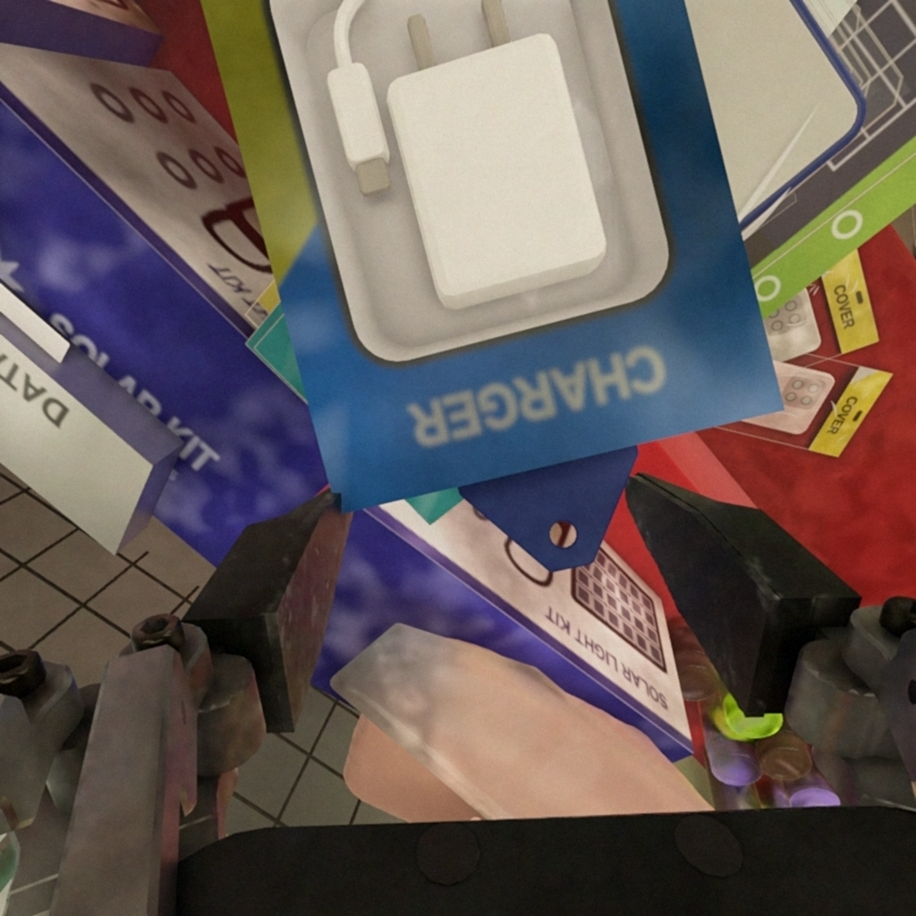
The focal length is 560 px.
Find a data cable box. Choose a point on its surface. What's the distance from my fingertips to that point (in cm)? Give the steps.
Where the fingertips would meet: pixel (490, 485), depth ≈ 13.4 cm
Data cable box: pixel (77, 468), depth ≈ 28.0 cm
Ahead = object depth - fingertip depth = 28.0 - 13.4 = 14.6 cm
Right of the fingertips ≈ -19.8 cm
Down from the fingertips ≈ -0.1 cm
Total distance = √(ahead² + right² + down²) = √(14.6² + (-19.8)² + (-0.1)²) = 24.6 cm
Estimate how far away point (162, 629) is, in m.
0.065
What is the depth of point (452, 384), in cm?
11.4
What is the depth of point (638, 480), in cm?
12.4
